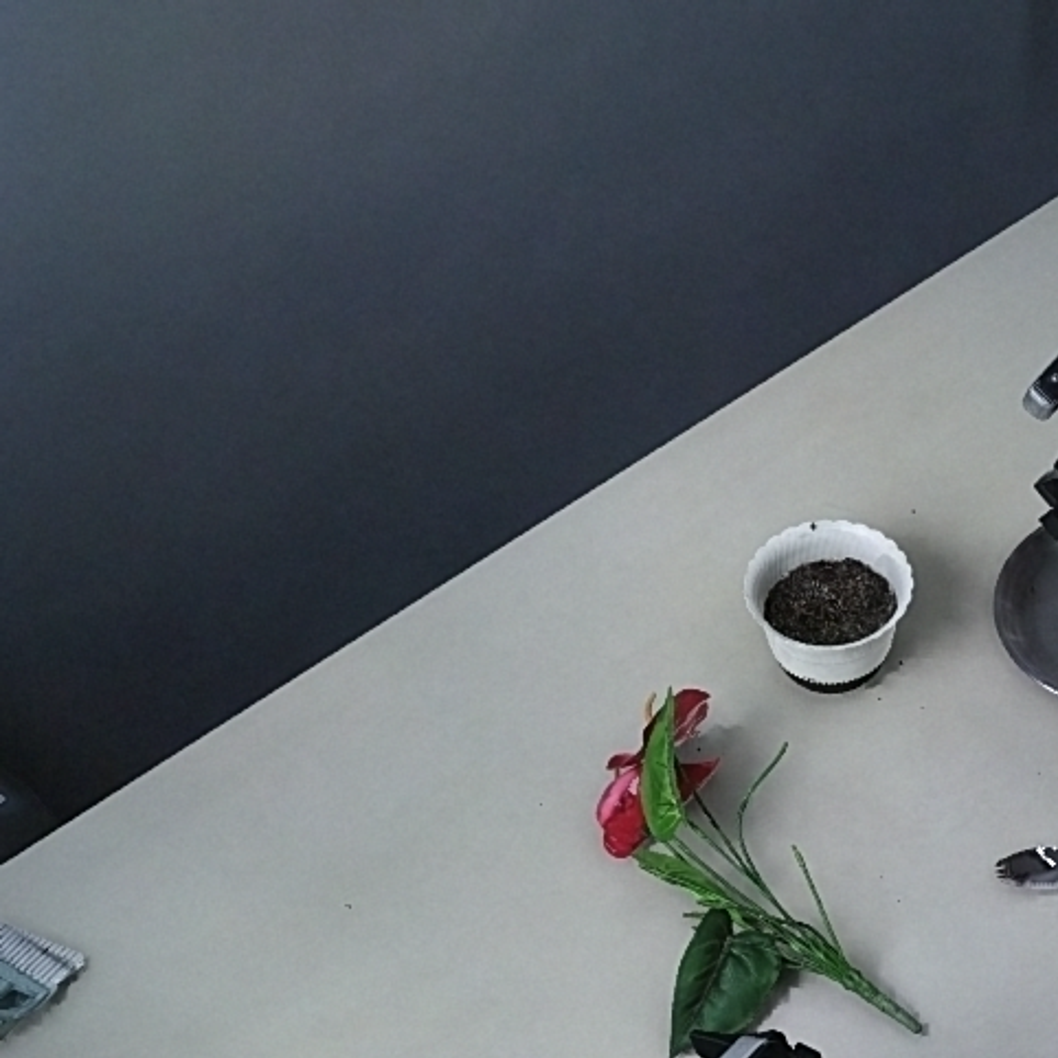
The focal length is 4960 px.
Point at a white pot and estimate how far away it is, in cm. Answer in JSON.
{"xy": [804, 661], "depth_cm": 362.2}
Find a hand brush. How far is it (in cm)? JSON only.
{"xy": [36, 980], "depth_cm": 349.9}
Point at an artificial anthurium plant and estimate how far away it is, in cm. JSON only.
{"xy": [738, 973], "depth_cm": 347.5}
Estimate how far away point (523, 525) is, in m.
4.37
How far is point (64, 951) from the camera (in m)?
3.52
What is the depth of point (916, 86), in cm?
431.4
